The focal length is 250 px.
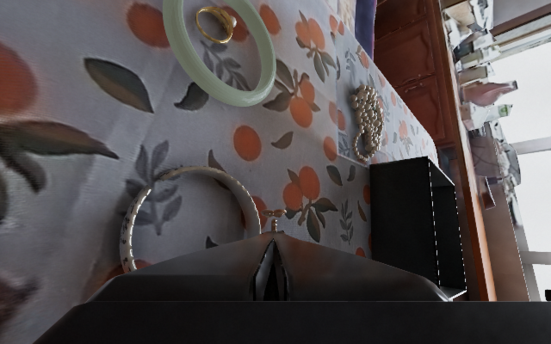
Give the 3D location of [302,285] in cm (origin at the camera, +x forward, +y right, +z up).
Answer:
(3.0, 0.3, -1.4)

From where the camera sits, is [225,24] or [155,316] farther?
[225,24]

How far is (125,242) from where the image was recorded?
0.09 meters

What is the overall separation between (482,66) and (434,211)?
1.60m

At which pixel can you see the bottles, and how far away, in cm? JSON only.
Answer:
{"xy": [476, 58], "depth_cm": 146.4}

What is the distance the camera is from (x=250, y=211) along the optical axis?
0.13m

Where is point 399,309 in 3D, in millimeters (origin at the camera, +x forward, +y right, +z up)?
(24, 12, -13)

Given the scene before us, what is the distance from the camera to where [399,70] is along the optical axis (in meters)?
1.58

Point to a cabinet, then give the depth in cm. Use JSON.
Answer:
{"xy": [444, 61], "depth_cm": 140.0}

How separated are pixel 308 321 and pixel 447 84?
172.7cm

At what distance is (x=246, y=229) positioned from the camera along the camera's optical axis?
139 mm

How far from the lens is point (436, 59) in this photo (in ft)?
4.75

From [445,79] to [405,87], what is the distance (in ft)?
0.70

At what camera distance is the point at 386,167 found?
10.27 inches

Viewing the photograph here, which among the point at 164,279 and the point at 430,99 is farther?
the point at 430,99

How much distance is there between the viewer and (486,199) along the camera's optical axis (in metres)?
1.36

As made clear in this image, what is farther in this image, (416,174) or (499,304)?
(416,174)

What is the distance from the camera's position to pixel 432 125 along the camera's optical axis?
4.567 ft

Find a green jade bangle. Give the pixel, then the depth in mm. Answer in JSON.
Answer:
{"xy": [212, 88], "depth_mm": 125}
